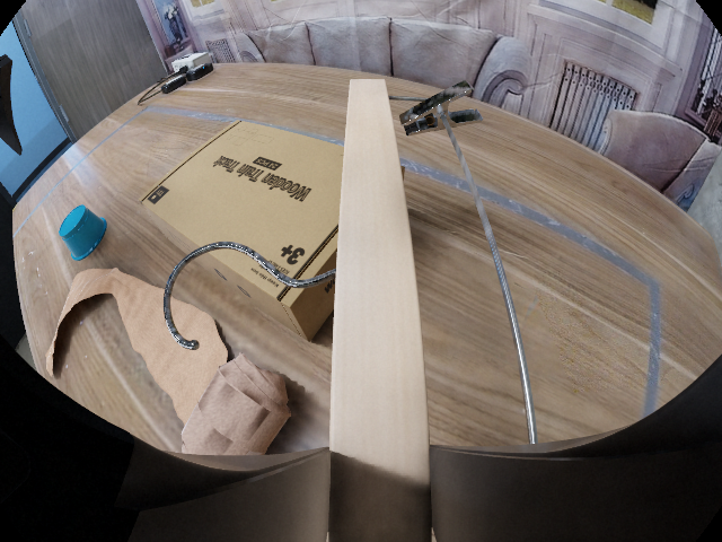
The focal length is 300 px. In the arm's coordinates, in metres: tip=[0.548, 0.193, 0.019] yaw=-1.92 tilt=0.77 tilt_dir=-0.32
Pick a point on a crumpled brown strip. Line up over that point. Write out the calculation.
Crumpled brown strip: pixel (207, 409)
Spot straight below the gripper: (372, 448)
Error right in the picture ~ -0.099 m
Error up in the picture ~ 0.015 m
Picture right, in the arm's axes = (cos(yaw), sin(yaw)) = (cos(-1.92), sin(-1.92)) = (-0.342, -0.940)
Picture up, in the arm's axes = (-sin(yaw), cos(yaw)) = (0.940, -0.342)
Move = error right * picture right + error up * picture up = -0.099 * (-0.342, -0.940) + 0.015 * (0.940, -0.342) = (0.048, 0.088) m
New position = tip + move = (0.548, 0.193) + (0.048, 0.088) = (0.596, 0.281) m
Distance to move = sqrt(0.048**2 + 0.088**2) = 0.100 m
Lined up already (within 0.02 m)? 0.100 >= 0.02, so no
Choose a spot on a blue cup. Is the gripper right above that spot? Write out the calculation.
Blue cup: pixel (75, 235)
Spot straight below the gripper: (372, 448)
Error right in the picture ~ -0.374 m
Error up in the picture ~ 0.179 m
Picture right, in the arm's axes = (cos(yaw), sin(yaw)) = (cos(-1.92), sin(-1.92)) = (-0.342, -0.940)
Picture up, in the arm's axes = (-sin(yaw), cos(yaw)) = (0.940, -0.342)
Move = error right * picture right + error up * picture up = -0.374 * (-0.342, -0.940) + 0.179 * (0.940, -0.342) = (0.296, 0.290) m
New position = tip + move = (0.548, 0.193) + (0.296, 0.290) = (0.844, 0.483) m
Distance to move = sqrt(0.296**2 + 0.290**2) = 0.414 m
Lined up (within 0.02 m)? 0.414 >= 0.02, so no
